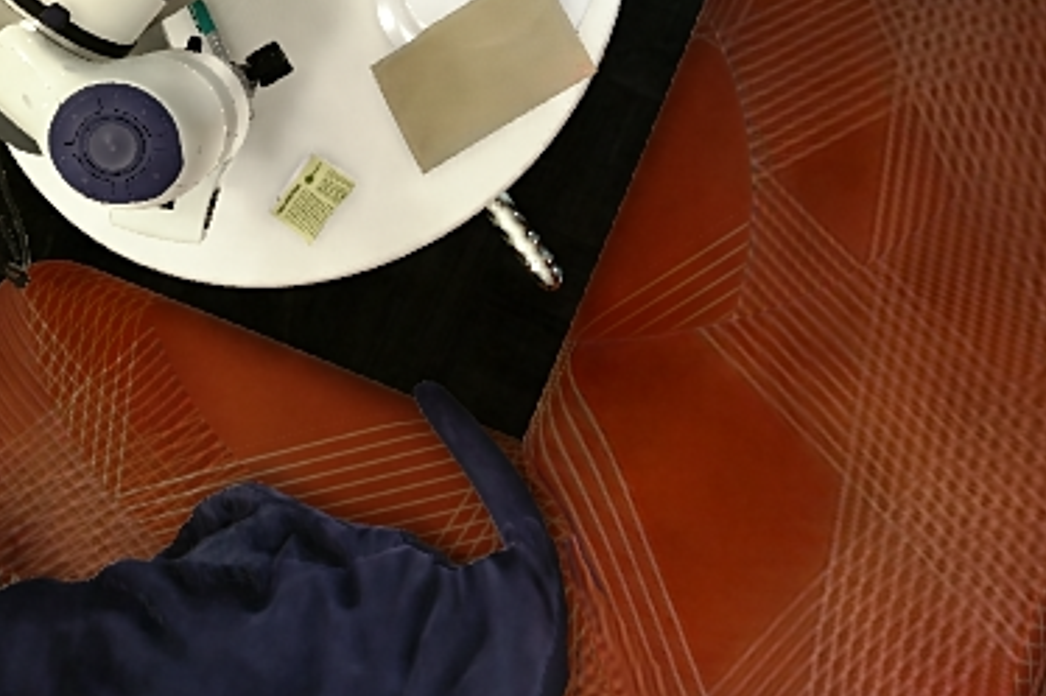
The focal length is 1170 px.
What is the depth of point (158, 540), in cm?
123.3
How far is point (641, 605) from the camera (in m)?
1.120
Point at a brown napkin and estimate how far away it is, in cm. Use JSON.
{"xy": [434, 113], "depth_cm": 95.6}
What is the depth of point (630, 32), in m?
1.703
